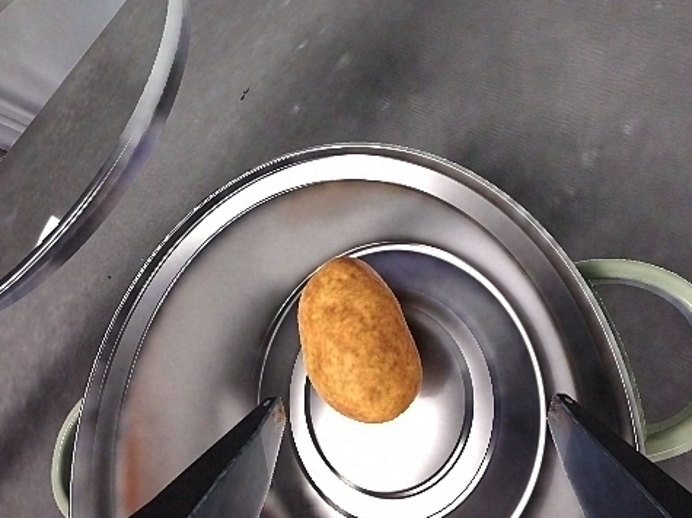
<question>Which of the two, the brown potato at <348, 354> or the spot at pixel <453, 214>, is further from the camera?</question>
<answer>brown potato at <348, 354></answer>
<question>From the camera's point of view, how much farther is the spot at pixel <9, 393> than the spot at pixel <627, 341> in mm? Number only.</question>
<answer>252</answer>
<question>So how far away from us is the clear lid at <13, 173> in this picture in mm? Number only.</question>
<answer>162</answer>
